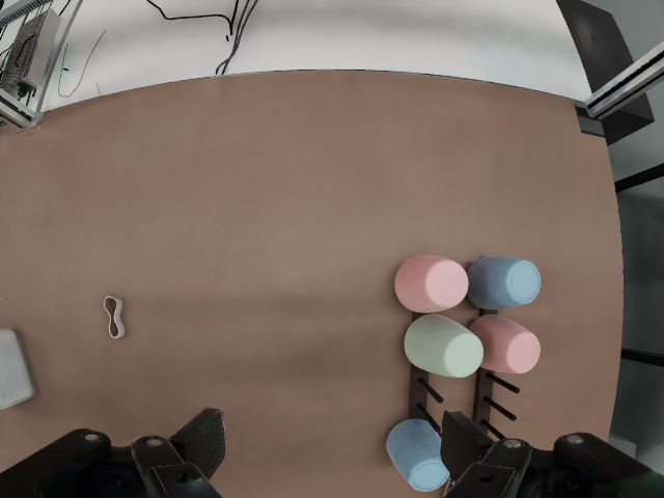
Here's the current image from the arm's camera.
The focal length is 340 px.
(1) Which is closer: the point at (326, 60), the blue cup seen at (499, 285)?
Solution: The blue cup seen at (499, 285).
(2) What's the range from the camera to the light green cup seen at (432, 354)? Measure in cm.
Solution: Around 37.9 cm.
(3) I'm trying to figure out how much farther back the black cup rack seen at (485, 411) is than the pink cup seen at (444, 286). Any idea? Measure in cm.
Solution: Around 8.6 cm.
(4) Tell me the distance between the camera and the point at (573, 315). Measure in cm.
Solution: Around 48.5 cm.
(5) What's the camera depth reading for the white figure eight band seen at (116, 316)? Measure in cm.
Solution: Around 46.2 cm.
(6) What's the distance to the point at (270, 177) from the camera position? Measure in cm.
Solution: Around 49.8 cm.
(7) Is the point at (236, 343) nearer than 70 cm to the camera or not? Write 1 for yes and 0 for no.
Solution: 1
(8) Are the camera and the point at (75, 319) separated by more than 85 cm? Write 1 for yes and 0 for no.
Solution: 0
